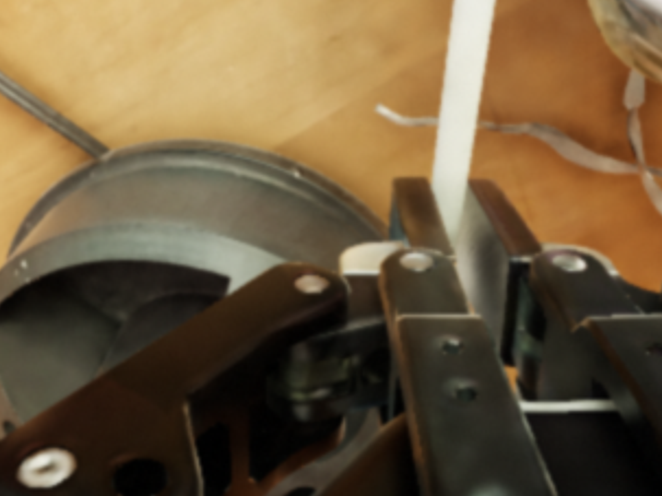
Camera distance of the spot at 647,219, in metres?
~0.277 meters.
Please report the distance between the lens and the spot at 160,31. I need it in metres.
~0.264 meters.
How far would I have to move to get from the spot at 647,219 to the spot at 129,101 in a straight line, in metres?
~0.179 meters.
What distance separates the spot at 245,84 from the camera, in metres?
~0.270 meters.
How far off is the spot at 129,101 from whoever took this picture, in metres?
~0.280 meters.
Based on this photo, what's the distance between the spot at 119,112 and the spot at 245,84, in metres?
~0.048 meters.
